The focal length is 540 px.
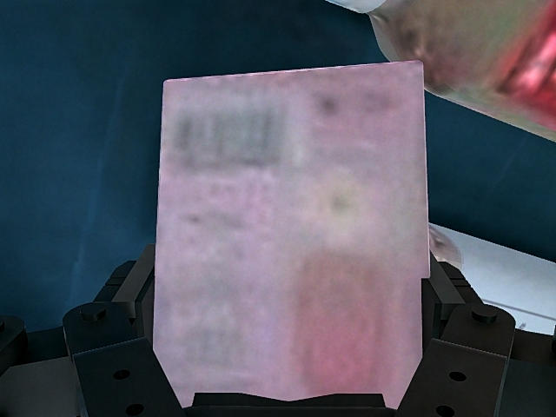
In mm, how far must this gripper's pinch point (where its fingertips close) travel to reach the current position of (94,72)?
90

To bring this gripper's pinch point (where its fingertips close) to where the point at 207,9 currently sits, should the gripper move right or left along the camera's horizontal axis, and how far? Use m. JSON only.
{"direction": "left", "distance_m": 0.025}

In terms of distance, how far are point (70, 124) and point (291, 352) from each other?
4.32 inches

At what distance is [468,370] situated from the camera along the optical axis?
0.08 m

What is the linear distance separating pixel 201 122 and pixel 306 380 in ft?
0.22

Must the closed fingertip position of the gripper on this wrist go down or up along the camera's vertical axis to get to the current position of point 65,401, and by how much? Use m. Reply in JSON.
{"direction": "down", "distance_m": 0.019}

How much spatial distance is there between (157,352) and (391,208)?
65mm

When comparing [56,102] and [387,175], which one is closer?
[387,175]

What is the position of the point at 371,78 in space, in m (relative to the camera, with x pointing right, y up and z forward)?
(0.023, 0.032, 0.132)

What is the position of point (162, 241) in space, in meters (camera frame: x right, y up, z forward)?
(-0.028, -0.008, 0.130)

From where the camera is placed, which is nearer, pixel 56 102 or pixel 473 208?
pixel 56 102

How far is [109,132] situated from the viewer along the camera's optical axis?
0.19m

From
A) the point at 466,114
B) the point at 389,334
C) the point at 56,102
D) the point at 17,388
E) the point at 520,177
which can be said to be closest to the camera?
the point at 17,388

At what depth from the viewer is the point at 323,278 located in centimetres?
12.9

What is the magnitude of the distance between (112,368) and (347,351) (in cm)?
6.1

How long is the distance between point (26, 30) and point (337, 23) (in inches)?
3.84

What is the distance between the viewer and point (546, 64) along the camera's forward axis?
0.441ft

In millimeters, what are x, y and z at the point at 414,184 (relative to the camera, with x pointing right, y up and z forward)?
(33, 6, 130)

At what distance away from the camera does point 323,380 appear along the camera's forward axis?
4.99 inches

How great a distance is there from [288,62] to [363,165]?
2.70 inches

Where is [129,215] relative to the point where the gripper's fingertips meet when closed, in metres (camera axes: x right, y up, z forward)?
(-0.058, 0.017, 0.050)

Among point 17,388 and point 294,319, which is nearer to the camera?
point 17,388

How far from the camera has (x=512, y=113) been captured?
0.478 ft

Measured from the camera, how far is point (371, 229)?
130 millimetres

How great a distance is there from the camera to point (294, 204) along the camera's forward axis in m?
0.13

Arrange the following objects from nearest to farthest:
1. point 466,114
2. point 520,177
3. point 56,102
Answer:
point 56,102 < point 466,114 < point 520,177

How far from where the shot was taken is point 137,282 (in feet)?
0.41
